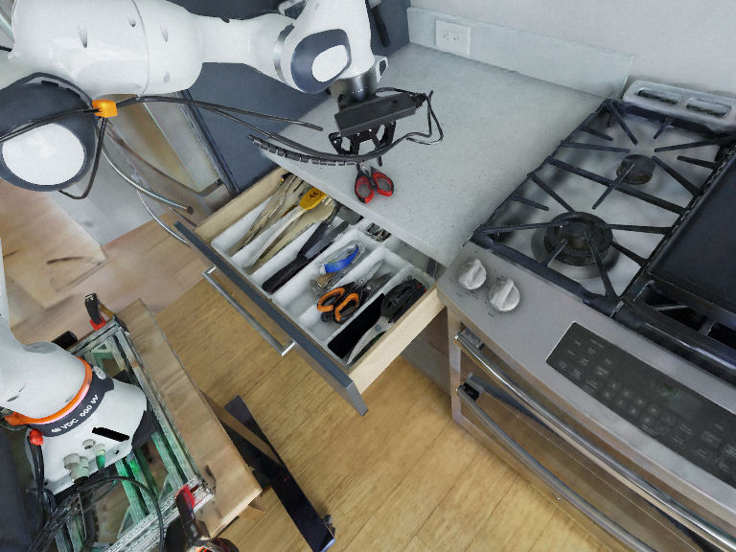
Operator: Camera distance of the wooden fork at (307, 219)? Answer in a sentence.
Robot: I'd estimate 1110 millimetres.
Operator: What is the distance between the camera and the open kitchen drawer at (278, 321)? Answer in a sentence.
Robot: The open kitchen drawer at (278, 321) sits about 861 millimetres away.
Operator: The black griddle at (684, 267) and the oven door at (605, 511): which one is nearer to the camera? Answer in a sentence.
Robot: That would be the black griddle.
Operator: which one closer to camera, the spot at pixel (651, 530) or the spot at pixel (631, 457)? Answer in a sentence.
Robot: The spot at pixel (631, 457) is closest.
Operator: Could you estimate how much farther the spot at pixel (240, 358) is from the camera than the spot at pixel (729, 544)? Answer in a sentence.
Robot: The gap is 1222 millimetres.
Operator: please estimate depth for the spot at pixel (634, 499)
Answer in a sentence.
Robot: That's 856 millimetres.
